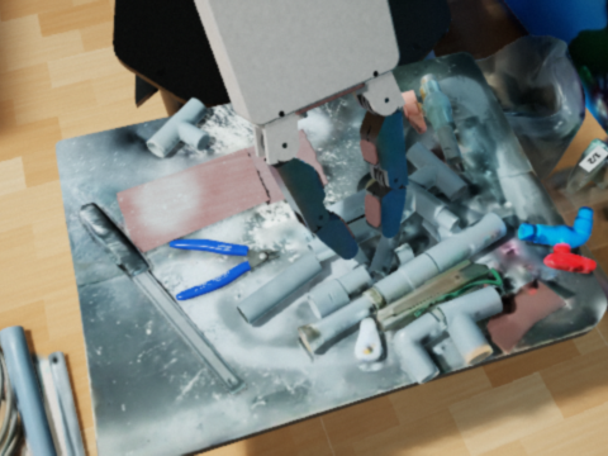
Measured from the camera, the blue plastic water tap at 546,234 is 67cm away.
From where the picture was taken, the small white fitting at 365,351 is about 62cm away.
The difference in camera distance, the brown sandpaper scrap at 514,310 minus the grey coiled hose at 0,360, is -28cm.
